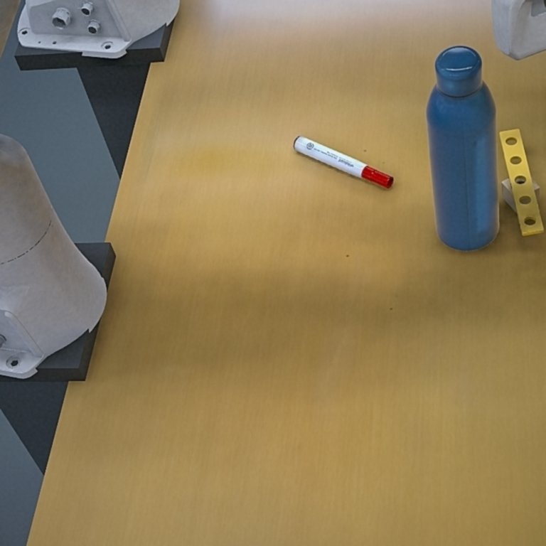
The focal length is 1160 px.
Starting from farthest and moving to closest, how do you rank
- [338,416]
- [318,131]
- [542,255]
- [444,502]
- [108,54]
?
[108,54], [318,131], [542,255], [338,416], [444,502]

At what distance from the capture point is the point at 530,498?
1064mm

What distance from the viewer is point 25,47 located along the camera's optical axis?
156.5 cm

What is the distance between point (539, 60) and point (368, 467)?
59.0cm

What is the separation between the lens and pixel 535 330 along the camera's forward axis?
1.18m

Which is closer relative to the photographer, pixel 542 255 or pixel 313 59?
pixel 542 255

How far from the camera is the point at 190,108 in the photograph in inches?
57.90

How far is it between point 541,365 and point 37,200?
1.706 ft

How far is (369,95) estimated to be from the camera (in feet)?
4.70

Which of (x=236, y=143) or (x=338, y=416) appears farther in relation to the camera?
(x=236, y=143)

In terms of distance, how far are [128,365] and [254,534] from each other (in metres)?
0.25

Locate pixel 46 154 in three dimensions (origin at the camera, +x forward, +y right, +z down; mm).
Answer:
(2896, -563, -294)

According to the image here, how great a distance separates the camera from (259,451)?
3.748ft

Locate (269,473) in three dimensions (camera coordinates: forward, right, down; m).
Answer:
(1.125, -0.003, 0.193)

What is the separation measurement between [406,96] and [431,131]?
290mm

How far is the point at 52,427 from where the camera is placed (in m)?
1.35

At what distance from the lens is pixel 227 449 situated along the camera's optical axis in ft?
3.77

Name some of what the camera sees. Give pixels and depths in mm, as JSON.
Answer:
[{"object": "blue bottle cap", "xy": [463, 67], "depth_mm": 1076}]
